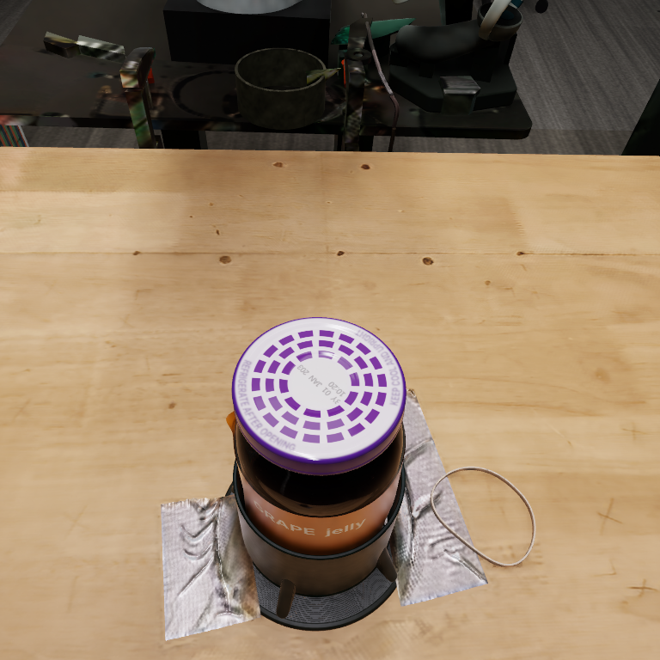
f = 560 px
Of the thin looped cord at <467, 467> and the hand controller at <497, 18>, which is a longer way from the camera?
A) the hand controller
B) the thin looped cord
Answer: A
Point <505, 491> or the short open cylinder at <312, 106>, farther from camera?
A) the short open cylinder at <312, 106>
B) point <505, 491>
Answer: A
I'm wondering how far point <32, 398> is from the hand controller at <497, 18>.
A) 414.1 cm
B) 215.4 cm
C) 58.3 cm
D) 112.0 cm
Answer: C
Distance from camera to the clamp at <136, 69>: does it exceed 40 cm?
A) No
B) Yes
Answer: B
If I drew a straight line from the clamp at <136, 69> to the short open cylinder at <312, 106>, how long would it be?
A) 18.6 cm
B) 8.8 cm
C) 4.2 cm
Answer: A
